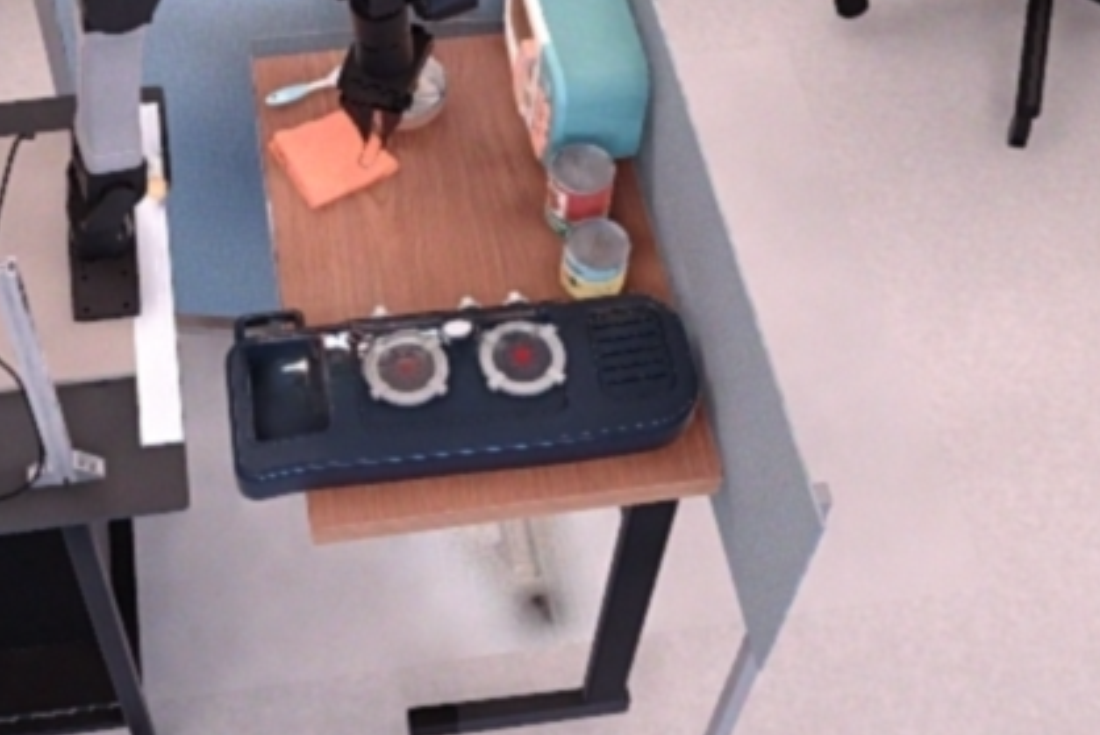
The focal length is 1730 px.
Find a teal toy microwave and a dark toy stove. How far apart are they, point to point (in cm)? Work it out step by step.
Teal toy microwave: at (567, 27), depth: about 178.6 cm
Dark toy stove: at (503, 383), depth: about 164.9 cm
Difference in the image plane: about 36.1 cm
Depth difference = 178.6 - 164.9 = 13.7 cm
Total distance = sqrt(difference in the image plane^2 + depth difference^2) = sqrt(36.1^2 + 13.7^2) = 38.6 cm
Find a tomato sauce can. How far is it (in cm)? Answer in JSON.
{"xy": [582, 180], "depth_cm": 176.5}
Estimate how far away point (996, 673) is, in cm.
227.3
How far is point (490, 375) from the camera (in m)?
1.66
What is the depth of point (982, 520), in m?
2.41
